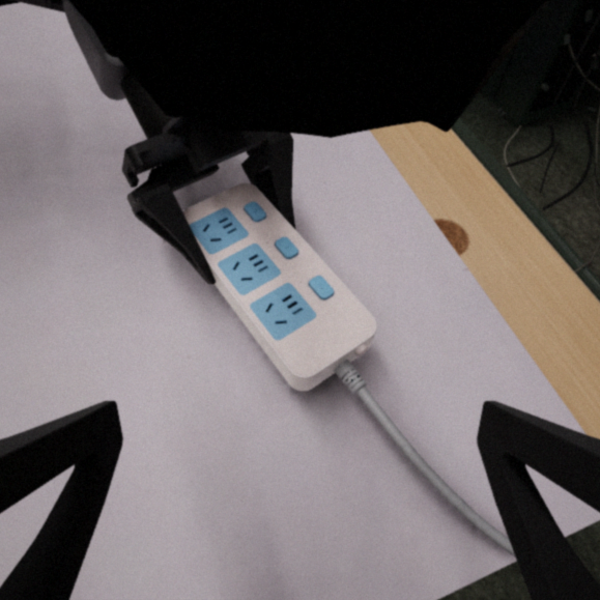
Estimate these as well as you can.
Operator: Which of the grey power cord @ (487,531) and the spot at (12,426) is the camera farther from?
Robot: The spot at (12,426) is deeper.
Operator: Could you estimate how much farther the spot at (578,160) is from the camera than the white power strip @ (294,330)?
Robot: My estimate is 1111 millimetres.
Operator: From the camera, how far is the spot at (150,292)?
Robot: The spot at (150,292) sits about 370 millimetres away.
Operator: How far off is the spot at (162,329) from the grey power cord @ (487,531)?
Robot: It's about 263 millimetres.
Operator: In this picture, how far from the camera is the spot at (19,427)?
Robot: Somewhere near 310 millimetres.
Operator: depth from camera for the spot at (162,329)
Robot: 353 millimetres, roughly.
